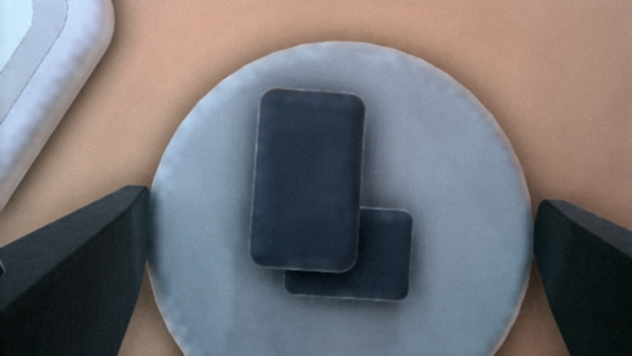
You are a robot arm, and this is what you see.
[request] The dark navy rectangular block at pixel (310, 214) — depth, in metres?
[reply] about 0.09 m
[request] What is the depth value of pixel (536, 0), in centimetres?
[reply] about 12 cm
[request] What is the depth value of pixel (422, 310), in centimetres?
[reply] about 11 cm
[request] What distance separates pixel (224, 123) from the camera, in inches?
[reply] about 4 in
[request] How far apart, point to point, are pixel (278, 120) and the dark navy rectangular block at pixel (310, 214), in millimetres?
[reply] about 16 mm
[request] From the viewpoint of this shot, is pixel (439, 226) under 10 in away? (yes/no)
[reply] yes
